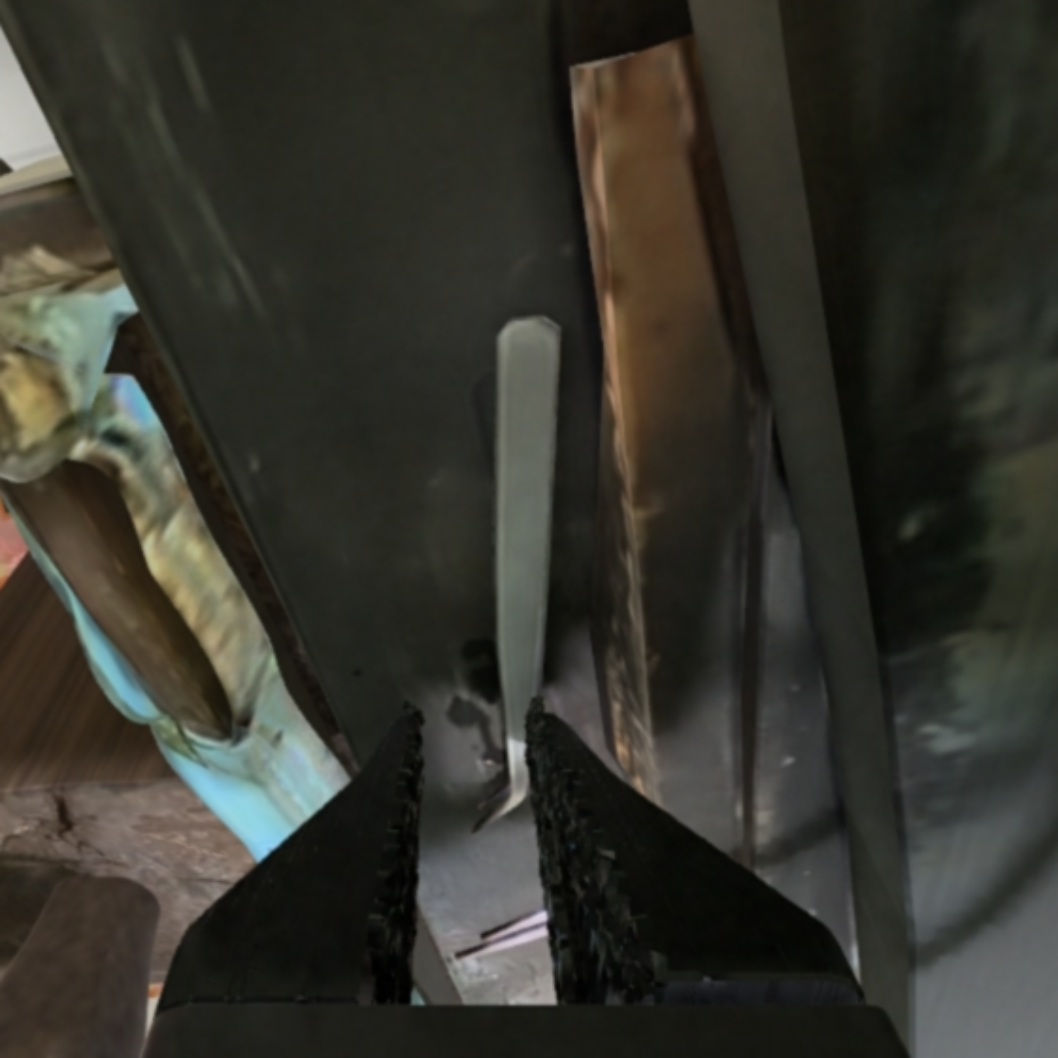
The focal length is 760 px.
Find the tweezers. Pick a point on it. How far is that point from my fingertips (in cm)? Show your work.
Where the fingertips would meet: at (475, 732), depth: about 15.4 cm
Tweezers: at (519, 529), depth: about 13.4 cm
Ahead = object depth - fingertip depth = 13.4 - 15.4 = -2.0 cm
Right of the fingertips: about 0.7 cm
Down from the fingertips: about -4.2 cm
Total distance = sqrt(ahead^2 + right^2 + down^2) = sqrt((-2.0)^2 + 0.7^2 + (-4.2)^2) = 4.7 cm
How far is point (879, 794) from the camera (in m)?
0.117
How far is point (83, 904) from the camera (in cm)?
29.6
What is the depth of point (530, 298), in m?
0.114
